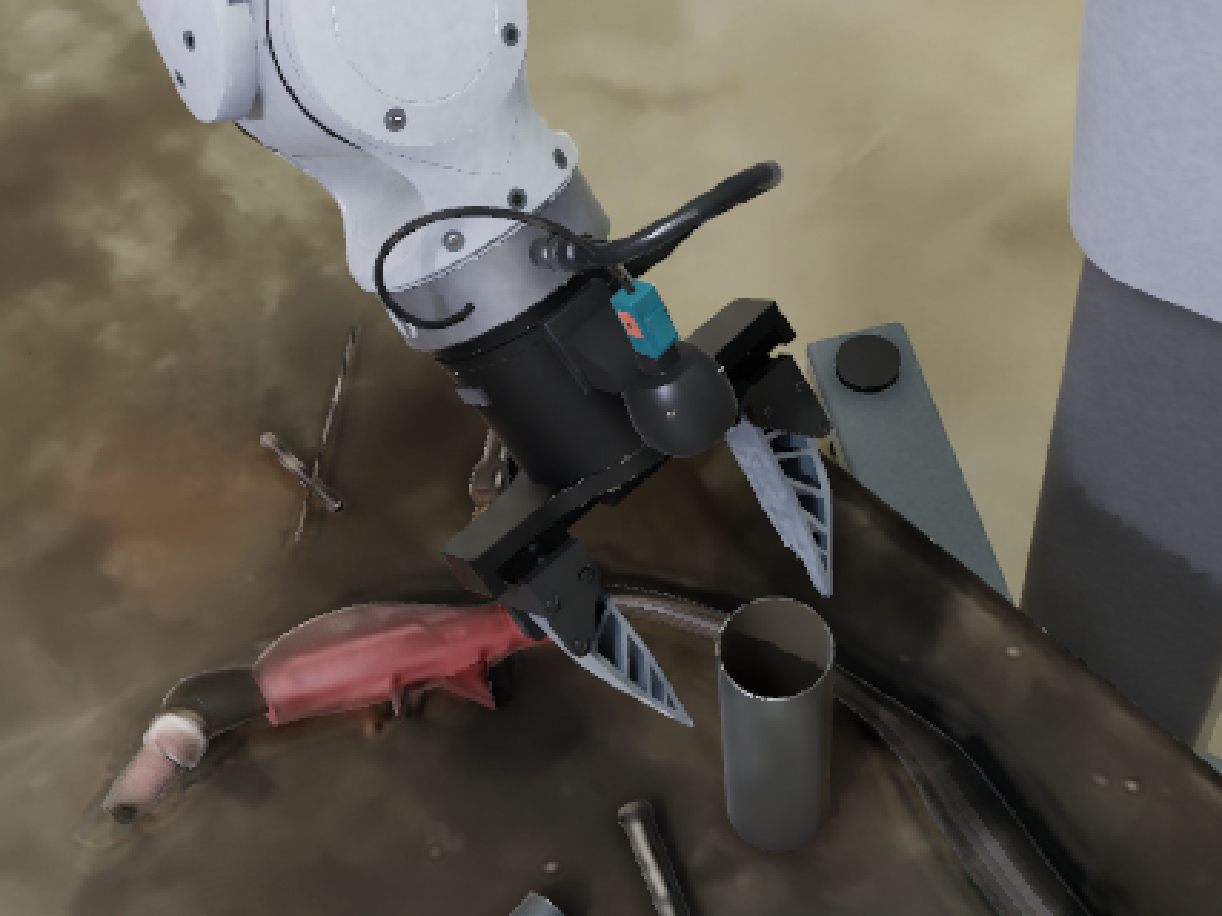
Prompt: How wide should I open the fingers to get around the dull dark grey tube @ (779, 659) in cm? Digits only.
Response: 4.0

